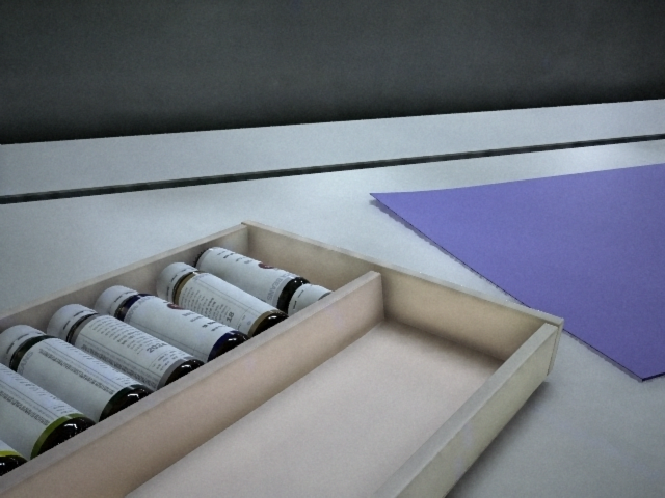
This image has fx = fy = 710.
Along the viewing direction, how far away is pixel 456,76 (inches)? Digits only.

33.2

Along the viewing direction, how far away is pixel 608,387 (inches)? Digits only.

11.9

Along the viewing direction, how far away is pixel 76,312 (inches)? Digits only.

11.6

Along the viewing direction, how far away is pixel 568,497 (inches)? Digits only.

9.4

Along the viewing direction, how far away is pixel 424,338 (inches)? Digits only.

12.9

